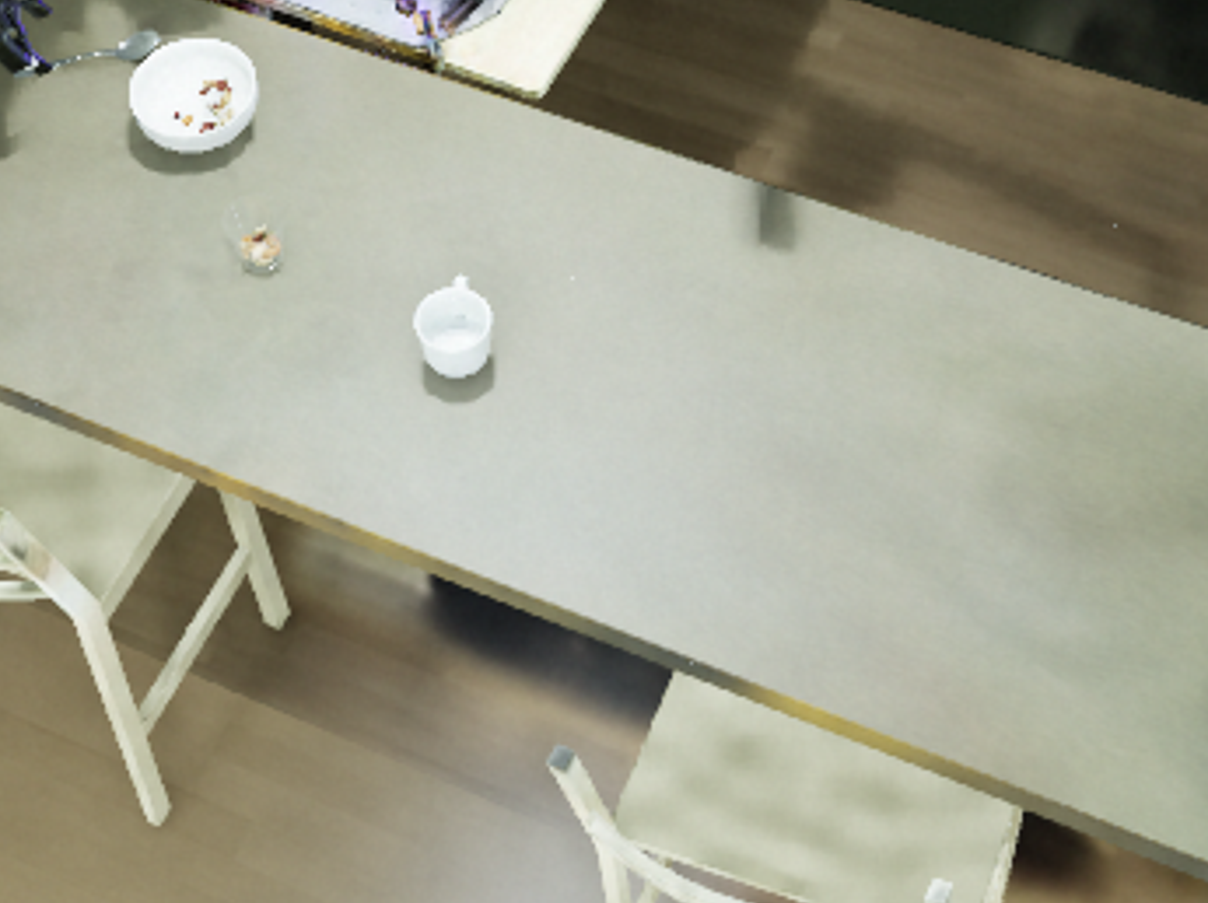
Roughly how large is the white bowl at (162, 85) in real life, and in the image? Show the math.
Real size ~ 16.4 cm
Opposite edges: (130, 94), (258, 94)
Apparent size = 258 - 130 = 128 px
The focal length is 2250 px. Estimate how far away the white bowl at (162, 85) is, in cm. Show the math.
Depth = focal length * real size / apparent size = 2250 * 16.4 / 128 = 288.3 cm
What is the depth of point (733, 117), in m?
4.036
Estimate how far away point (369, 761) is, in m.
3.403
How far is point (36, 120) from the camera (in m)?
2.948
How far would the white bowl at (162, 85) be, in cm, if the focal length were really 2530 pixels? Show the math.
Depth = focal length * real size / apparent size = 2530 * 16.4 / 128 = 324.2 cm
